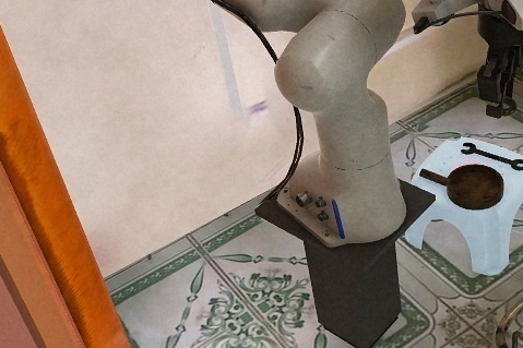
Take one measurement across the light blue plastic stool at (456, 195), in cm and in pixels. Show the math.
True size ≈ 21.1 cm
Edges: (412, 177), (512, 219)
Apparent size = √((512 - 412)² + (219 - 177)²) = 108 px
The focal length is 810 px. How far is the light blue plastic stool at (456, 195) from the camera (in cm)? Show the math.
Distance = focal length · true size / apparent size = 810 · 21.1 / 108 = 158.2 cm
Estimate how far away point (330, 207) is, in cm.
129.2
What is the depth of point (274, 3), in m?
1.148
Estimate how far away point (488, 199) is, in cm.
154.7
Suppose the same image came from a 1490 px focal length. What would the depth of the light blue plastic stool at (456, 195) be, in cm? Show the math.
Distance = focal length · true size / apparent size = 1490 · 21.1 / 108 = 291.1 cm
